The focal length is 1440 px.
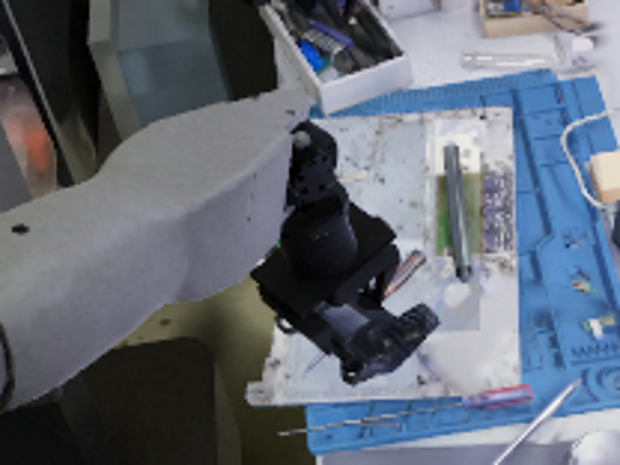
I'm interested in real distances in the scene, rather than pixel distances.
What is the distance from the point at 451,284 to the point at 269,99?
398 millimetres

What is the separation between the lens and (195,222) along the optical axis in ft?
2.986

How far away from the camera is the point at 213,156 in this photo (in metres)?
0.944

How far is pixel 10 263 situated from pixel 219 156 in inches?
7.30

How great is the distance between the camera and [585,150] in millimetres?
1454

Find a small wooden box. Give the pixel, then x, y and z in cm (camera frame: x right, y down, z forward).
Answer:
[520,4], at (23.4, -25.3, 157.9)

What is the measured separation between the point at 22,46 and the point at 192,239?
54.64 inches

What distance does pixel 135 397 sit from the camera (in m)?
1.956

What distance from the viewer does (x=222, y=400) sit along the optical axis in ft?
6.545

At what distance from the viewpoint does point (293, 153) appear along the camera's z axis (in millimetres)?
1019

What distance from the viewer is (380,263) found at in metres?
1.148

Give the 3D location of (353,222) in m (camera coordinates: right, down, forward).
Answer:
(0.035, -0.009, 1.155)

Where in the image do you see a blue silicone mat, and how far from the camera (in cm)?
(549, 311), 132.3 cm

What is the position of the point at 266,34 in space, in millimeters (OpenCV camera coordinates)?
(-76, -347, 2502)

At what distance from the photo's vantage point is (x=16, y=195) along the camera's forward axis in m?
1.512
